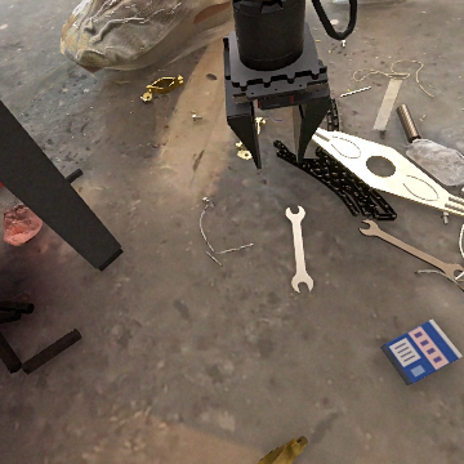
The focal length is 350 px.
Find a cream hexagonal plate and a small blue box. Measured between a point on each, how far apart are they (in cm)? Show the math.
Cream hexagonal plate: pixel (422, 187), depth ~ 42.6 cm
Small blue box: pixel (419, 348), depth ~ 33.6 cm
Offset in the image plane ~ 17.7 cm
Depth offset = 42.6 - 33.6 = 9.0 cm
Distance = sqrt(offset in the image plane**2 + depth offset**2) = sqrt(17.7**2 + 9.0**2) = 19.9 cm
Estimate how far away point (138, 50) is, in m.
0.58
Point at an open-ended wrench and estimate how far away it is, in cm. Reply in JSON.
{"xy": [300, 271], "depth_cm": 40.7}
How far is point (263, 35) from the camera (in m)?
0.27
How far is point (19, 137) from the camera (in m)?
0.27
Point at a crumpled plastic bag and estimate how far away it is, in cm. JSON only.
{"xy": [438, 163], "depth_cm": 44.1}
